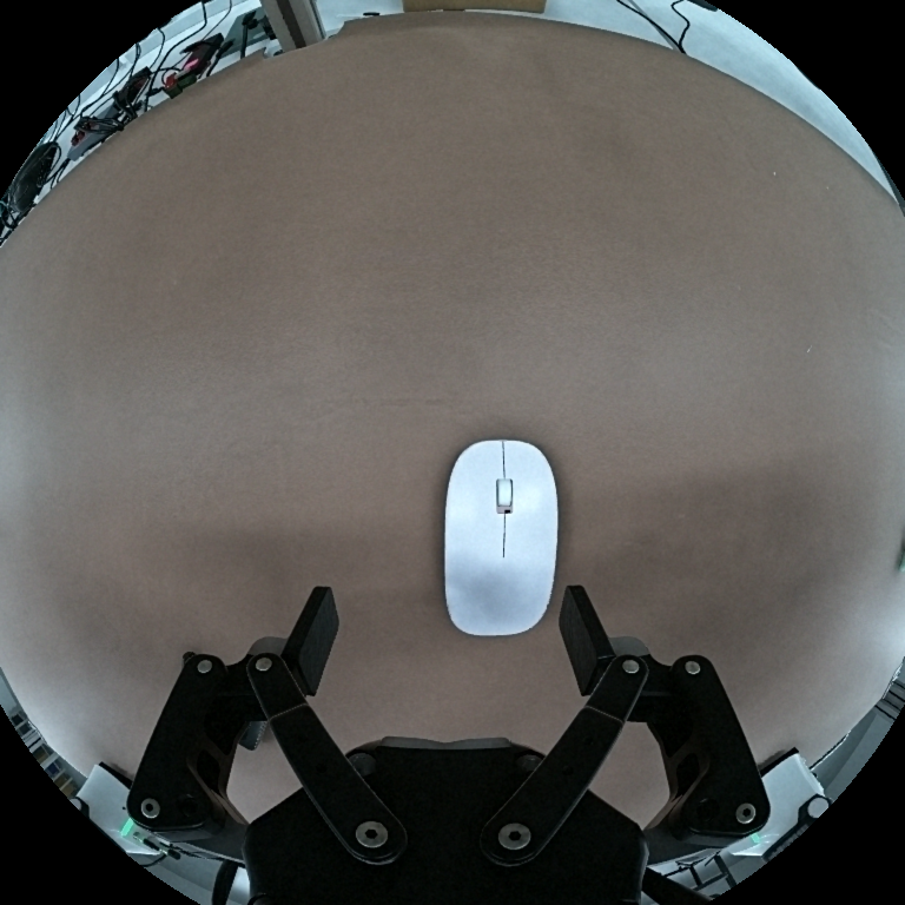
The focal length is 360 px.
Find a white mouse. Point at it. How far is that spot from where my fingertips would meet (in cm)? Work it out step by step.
Where the fingertips would meet: pixel (448, 587), depth ≈ 13.7 cm
White mouse: pixel (487, 479), depth ≈ 18.0 cm
Ahead = object depth - fingertip depth = 18.0 - 13.7 = 4.3 cm
Right of the fingertips ≈ 1.9 cm
Down from the fingertips ≈ -4.1 cm
Total distance = √(ahead² + right² + down²) = √(4.3² + 1.9² + (-4.1)²) = 6.2 cm
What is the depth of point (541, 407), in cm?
19.7
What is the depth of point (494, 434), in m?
0.198
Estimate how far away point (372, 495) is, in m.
0.200
